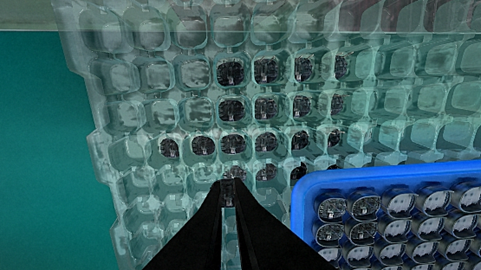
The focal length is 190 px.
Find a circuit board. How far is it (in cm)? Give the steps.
Location: (226, 106)
Endpoints: (218, 110), (244, 110)
Span in pixels = 244 - 218 = 26 px
Actual span ≈ 2.4 cm
Depth = focal length · actual span / span in pixels = 190 · 2.4 / 26 = 17.5 cm
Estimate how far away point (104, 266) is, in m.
0.23
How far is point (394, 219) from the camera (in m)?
0.17
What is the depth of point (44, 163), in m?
0.19
